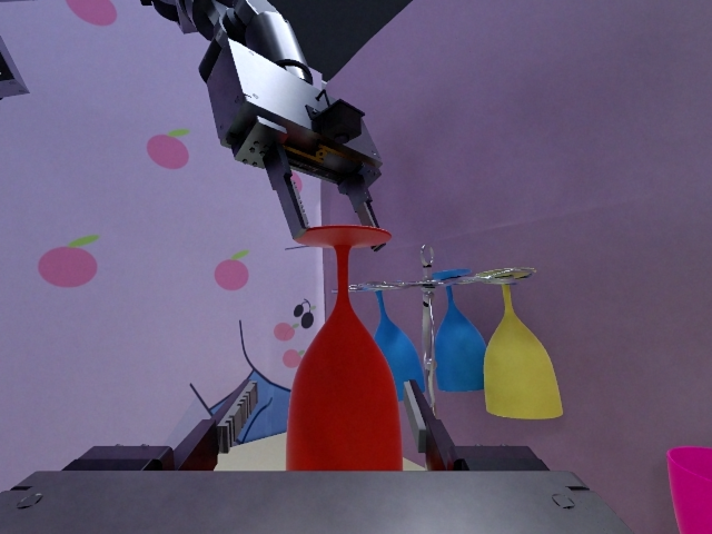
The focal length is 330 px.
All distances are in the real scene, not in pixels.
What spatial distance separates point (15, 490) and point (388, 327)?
44.5 cm

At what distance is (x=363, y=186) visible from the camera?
299 mm

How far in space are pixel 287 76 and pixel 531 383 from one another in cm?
39.4

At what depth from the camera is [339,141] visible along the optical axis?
26.5 cm

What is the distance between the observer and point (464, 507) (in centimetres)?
7.7

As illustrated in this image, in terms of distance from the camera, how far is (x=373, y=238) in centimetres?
24.5

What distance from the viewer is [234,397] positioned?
16.0 centimetres

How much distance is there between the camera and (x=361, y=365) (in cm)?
21.5

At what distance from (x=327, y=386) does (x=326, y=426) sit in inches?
0.90

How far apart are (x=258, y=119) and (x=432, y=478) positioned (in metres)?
0.227

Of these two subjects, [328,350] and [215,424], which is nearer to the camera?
[215,424]

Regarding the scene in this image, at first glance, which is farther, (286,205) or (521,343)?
(521,343)

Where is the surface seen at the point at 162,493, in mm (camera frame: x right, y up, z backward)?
(-47, -55, -81)

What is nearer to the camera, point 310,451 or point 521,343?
point 310,451

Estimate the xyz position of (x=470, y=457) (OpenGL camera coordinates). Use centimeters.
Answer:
(3.3, -5.6, -9.7)

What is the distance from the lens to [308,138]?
272 mm

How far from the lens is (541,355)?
38.1cm
